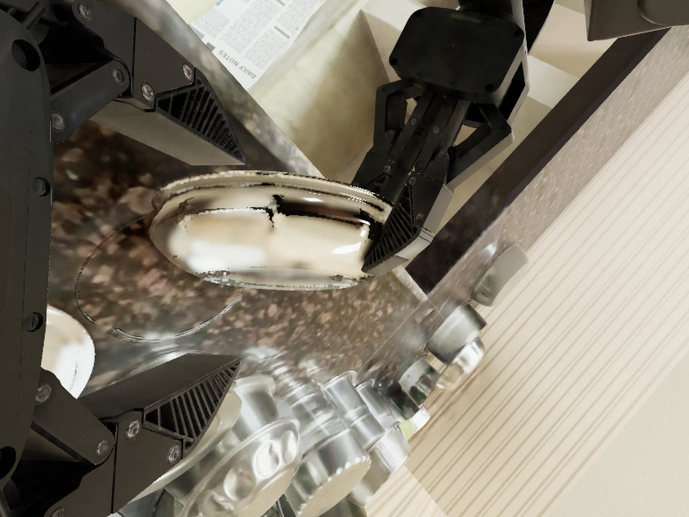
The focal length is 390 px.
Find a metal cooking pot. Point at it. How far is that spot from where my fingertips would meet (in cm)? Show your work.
Where the fingertips would meet: pixel (233, 258), depth: about 19.6 cm
Metal cooking pot: pixel (449, 337), depth: about 127.5 cm
Forward = object depth - fingertip depth = 127.5 - 19.6 = 107.9 cm
Right of the fingertips: about 28.3 cm
Down from the fingertips: about 31.3 cm
Total distance = sqrt(forward^2 + right^2 + down^2) = sqrt(107.9^2 + 28.3^2 + 31.3^2) = 115.9 cm
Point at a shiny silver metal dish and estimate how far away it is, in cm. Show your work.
Pixel: (250, 239)
Edge pixels: (151, 222), (380, 237)
Size in the image = sqrt((380 - 151)^2 + (237 - 222)^2) = 229 px
Real size: about 13.9 cm
Distance from the camera = focal length * real size / size in the image = 390 * 13.9 / 229 = 23.7 cm
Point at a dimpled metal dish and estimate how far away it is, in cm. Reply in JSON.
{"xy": [274, 443], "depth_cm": 52.6}
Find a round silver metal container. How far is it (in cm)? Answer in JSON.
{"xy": [337, 454], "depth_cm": 62.1}
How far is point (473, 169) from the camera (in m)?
0.249
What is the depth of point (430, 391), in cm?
131.4
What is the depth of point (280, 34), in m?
1.395
